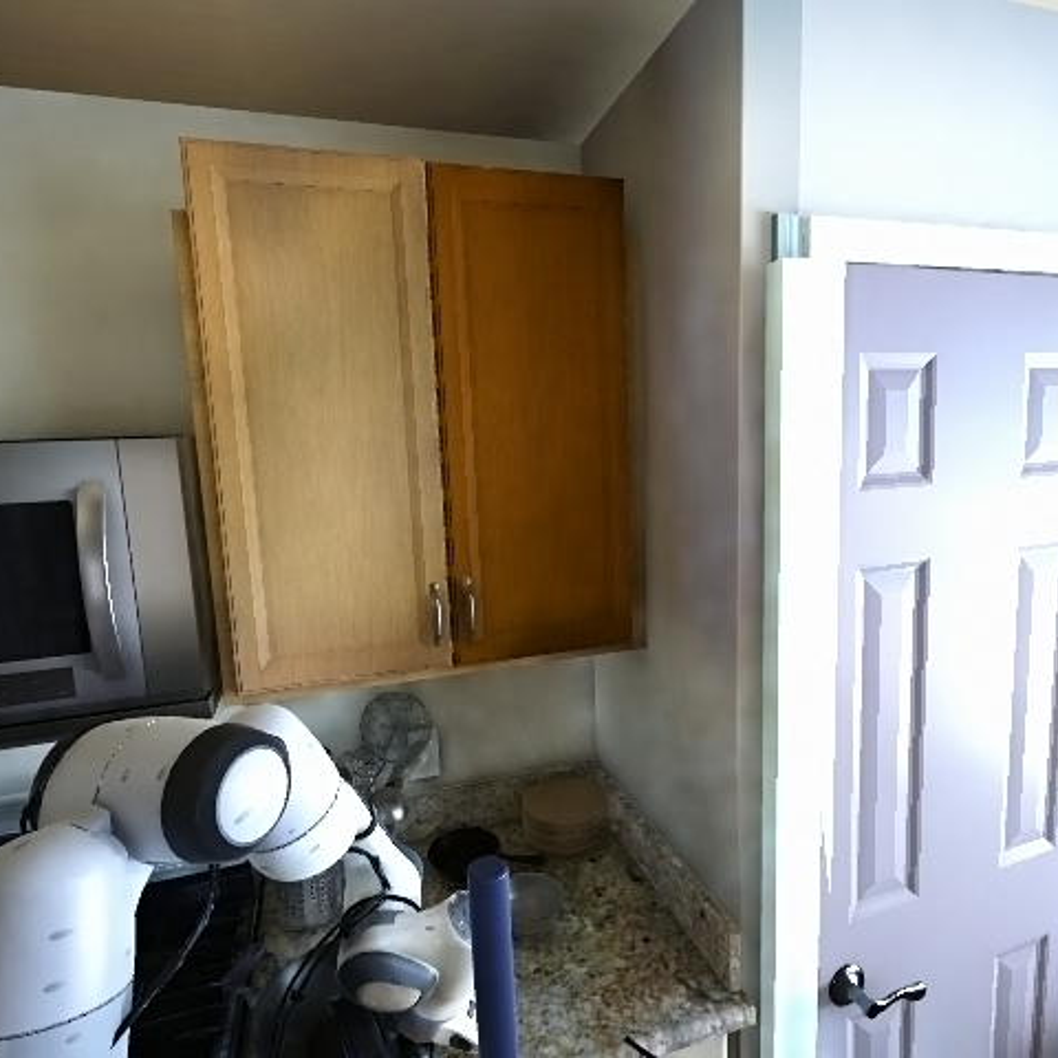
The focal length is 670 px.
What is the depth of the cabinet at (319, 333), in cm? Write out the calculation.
True size ≈ 84.0 cm
Edge pixels: (300, 147), (355, 678)
Size in pixels = sqrt((355 - 300)^2 + (678 - 147)^2) = 534 px
Distance from the camera = focal length * true size / size in pixels = 670 * 84.0 / 534 = 105.4 cm
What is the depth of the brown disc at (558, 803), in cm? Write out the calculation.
True size ≈ 19.6 cm
Edge pixels: (520, 803), (608, 803)
Size in pixels = 608 - 520 = 88 px
Distance from the camera = focal length * true size / size in pixels = 670 * 19.6 / 88 = 149.2 cm
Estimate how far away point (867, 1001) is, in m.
1.041
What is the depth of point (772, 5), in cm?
90.2
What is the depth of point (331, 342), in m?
1.068
